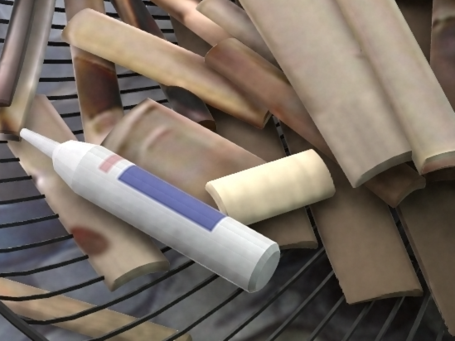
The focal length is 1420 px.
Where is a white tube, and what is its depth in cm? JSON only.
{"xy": [133, 184], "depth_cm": 46.1}
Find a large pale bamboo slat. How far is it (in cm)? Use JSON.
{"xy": [354, 124], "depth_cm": 47.7}
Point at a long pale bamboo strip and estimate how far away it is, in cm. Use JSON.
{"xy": [375, 8], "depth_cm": 50.5}
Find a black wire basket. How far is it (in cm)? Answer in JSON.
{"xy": [29, 330], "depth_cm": 40.8}
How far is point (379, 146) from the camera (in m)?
0.469
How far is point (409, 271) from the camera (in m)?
0.458
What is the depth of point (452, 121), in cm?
47.1
